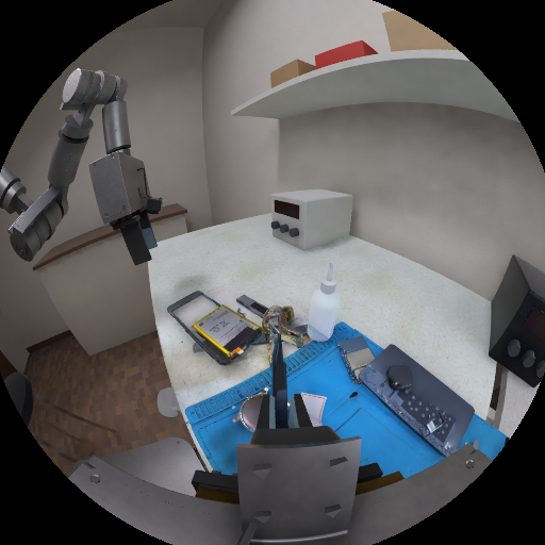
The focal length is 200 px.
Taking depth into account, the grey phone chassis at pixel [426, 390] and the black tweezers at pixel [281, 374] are 0.183 meters apart.
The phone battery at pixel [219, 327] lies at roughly 0.261 meters from the camera.
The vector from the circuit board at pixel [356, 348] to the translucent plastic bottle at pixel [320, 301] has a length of 0.086 meters.
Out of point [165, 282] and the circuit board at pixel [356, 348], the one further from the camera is point [165, 282].
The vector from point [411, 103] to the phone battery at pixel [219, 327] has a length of 0.644 meters.
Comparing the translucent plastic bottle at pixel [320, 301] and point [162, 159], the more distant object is point [162, 159].
